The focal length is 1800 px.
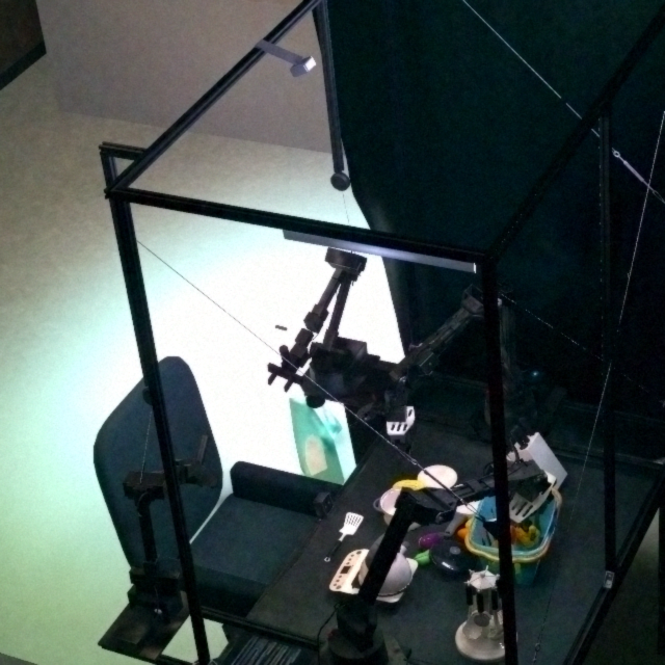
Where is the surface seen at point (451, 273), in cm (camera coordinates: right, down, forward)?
(30.9, -15.3, 468.1)

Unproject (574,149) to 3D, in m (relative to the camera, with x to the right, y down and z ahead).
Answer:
(0.444, -0.337, 3.311)

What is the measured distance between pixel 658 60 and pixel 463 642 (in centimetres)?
138.8

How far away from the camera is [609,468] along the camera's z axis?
398.4 cm

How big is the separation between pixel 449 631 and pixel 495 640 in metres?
0.137

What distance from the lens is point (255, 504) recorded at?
489.3cm

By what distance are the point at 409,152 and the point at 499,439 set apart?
1452mm

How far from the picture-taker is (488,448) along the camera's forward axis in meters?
4.642

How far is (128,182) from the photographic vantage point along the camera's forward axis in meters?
3.367

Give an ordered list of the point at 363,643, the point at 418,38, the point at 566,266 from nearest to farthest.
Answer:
the point at 363,643 < the point at 418,38 < the point at 566,266

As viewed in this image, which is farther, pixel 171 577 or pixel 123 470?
pixel 123 470

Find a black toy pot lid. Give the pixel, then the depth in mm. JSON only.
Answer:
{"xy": [445, 560], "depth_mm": 4269}

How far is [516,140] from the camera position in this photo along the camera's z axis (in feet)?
14.394

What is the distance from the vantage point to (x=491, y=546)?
167.90 inches

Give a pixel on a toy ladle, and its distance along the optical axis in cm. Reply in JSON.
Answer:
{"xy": [476, 633], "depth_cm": 405.6}

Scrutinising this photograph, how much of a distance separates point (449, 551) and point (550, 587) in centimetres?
25.7

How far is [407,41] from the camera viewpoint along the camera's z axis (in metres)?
4.373

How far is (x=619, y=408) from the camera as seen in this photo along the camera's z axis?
469.6 cm

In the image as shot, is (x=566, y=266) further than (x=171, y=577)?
Yes

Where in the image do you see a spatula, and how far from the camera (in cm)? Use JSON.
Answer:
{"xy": [348, 527], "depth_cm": 443.8}
